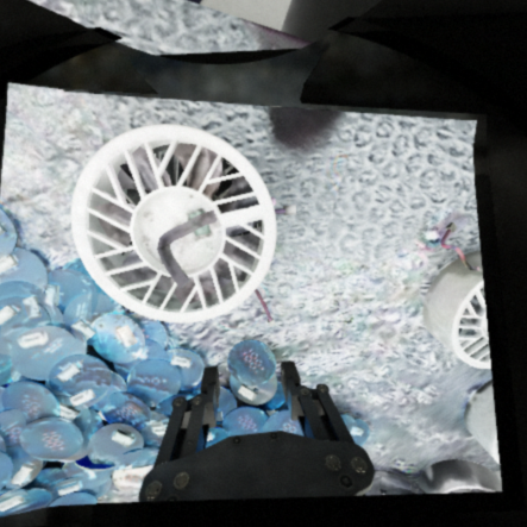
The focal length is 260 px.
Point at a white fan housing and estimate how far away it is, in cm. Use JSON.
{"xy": [184, 227], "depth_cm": 9.6}
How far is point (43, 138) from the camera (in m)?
0.130
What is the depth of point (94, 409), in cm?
17.0
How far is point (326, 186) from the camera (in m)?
0.150
